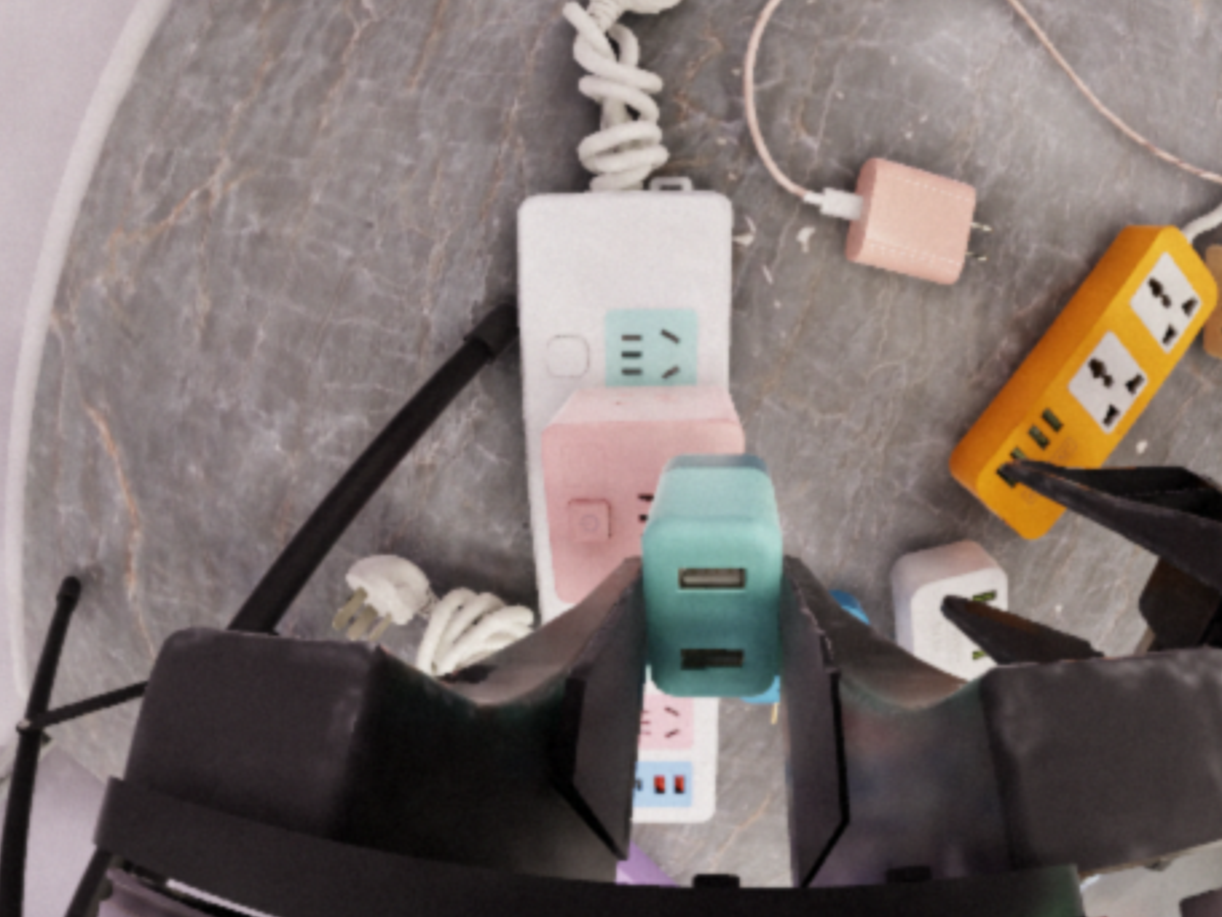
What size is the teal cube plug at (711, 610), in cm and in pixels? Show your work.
Real size: about 5.6 cm
Opposite edges: (711, 453), (711, 697)
Apparent size = 697 - 453 = 244 px
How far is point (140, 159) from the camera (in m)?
0.201
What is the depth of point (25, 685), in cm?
33.2
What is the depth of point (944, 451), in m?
0.284
